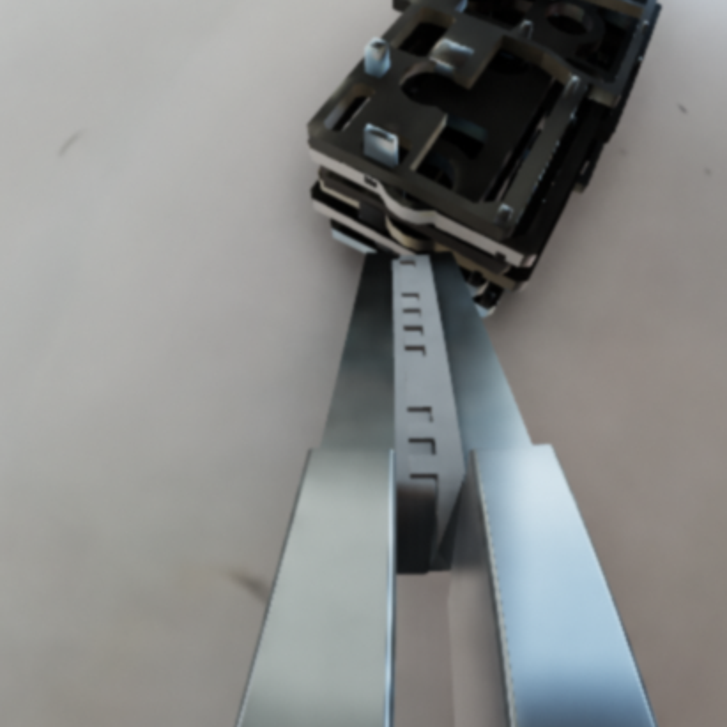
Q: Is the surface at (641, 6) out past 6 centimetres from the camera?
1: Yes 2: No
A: 1
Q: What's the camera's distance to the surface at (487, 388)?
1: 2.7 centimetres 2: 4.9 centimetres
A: 2
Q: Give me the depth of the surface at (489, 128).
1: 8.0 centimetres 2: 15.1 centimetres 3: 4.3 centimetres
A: 1
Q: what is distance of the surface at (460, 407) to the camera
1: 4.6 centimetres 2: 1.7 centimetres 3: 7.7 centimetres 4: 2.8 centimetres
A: 1
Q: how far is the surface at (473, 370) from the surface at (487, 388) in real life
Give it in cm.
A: 0.3 centimetres
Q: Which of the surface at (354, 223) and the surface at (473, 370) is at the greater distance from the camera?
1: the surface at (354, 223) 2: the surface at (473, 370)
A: 1
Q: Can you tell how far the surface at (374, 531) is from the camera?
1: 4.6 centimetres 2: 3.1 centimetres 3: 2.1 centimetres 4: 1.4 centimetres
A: 2
